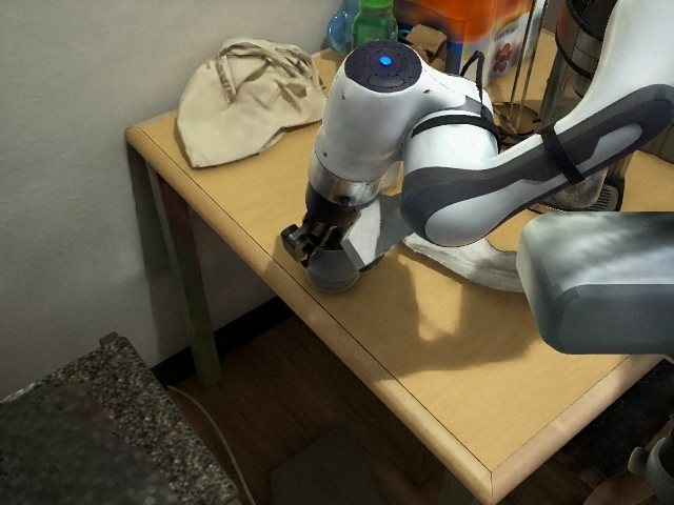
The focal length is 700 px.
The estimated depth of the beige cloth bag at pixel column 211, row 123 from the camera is 1.18 m.
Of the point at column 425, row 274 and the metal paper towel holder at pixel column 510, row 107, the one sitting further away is the metal paper towel holder at pixel column 510, row 107.
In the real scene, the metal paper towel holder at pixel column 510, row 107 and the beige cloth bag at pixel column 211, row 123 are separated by 0.53 m, point to point.
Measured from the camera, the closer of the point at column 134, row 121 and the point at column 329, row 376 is the point at column 134, row 121.
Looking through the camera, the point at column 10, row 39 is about 1.06 m away.
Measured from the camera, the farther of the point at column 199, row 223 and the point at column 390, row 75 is the point at column 199, row 223.
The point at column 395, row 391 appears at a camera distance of 0.88 m.
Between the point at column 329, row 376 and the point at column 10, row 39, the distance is 1.11 m.
